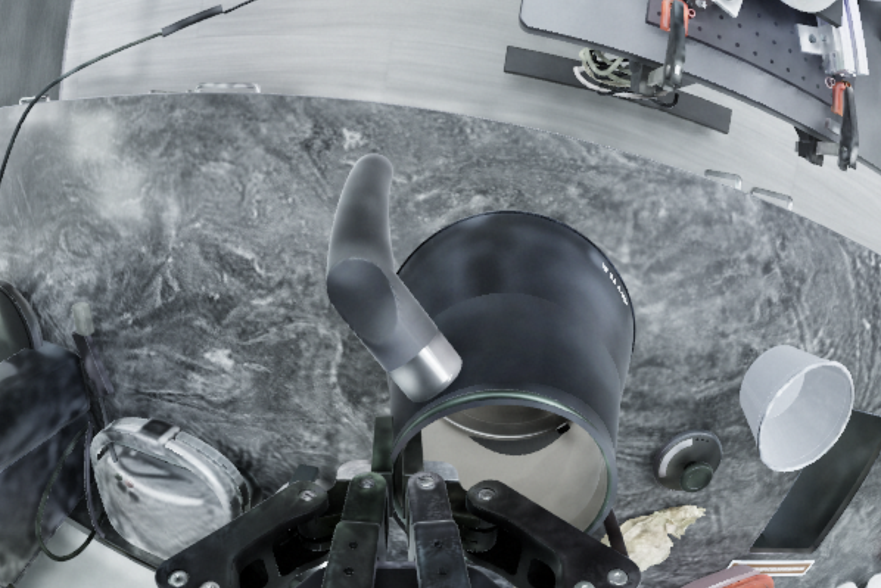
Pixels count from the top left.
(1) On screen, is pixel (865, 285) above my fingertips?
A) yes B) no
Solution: A
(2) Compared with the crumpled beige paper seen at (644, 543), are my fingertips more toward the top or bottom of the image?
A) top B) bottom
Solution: A
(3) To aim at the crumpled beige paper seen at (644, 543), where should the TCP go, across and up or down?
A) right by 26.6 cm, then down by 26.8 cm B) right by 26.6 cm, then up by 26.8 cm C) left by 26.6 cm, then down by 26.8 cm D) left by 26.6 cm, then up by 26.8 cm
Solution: A
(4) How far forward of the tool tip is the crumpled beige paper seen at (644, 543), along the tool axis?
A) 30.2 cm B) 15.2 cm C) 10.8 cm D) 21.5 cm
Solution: B
